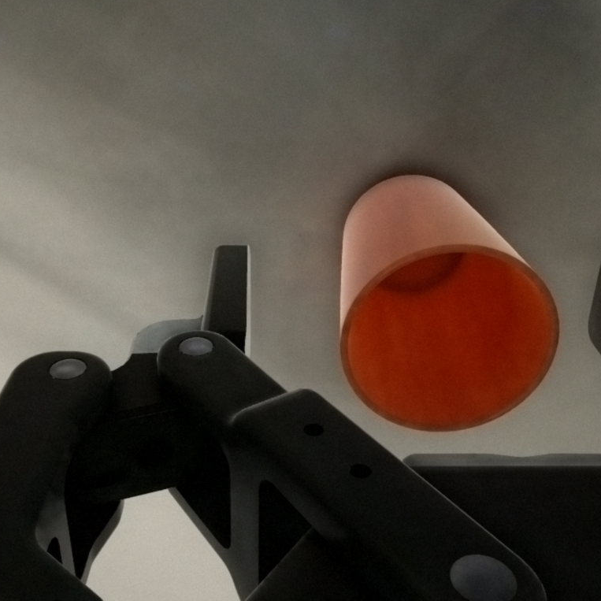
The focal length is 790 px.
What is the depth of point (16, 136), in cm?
18.5
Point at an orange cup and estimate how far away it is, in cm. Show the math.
Pixel: (466, 337)
Edges: (343, 230), (518, 405)
Apparent size = sqrt((518 - 343)**2 + (405 - 230)**2) = 247 px
True size ~ 5.3 cm
Depth = focal length * true size / apparent size = 790 * 5.3 / 247 = 17.0 cm
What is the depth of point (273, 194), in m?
0.19
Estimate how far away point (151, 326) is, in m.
0.13
